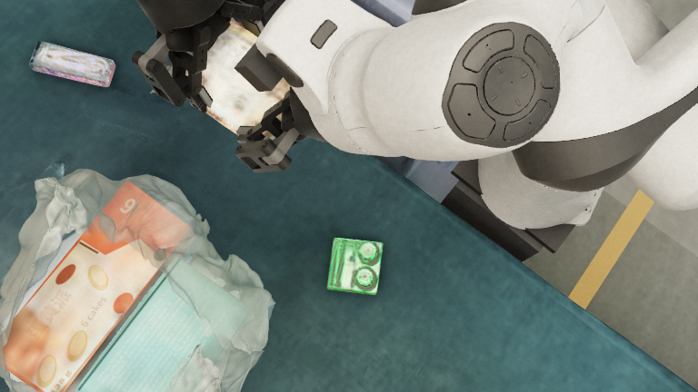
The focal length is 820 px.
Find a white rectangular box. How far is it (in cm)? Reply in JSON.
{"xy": [92, 68], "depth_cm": 106.8}
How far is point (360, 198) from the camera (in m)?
1.075
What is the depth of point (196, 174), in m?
1.066
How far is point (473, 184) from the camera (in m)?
1.080
